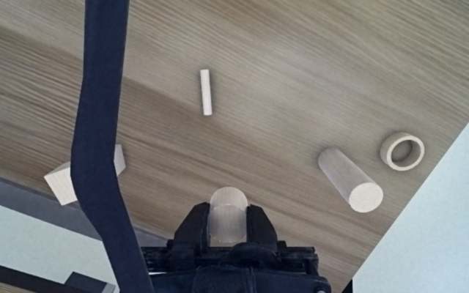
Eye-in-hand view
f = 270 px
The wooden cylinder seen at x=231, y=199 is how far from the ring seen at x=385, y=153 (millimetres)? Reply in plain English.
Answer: 212 millimeters
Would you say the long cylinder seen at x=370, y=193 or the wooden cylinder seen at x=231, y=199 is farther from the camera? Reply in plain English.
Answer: That's the long cylinder.
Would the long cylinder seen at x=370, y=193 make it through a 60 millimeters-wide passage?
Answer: yes
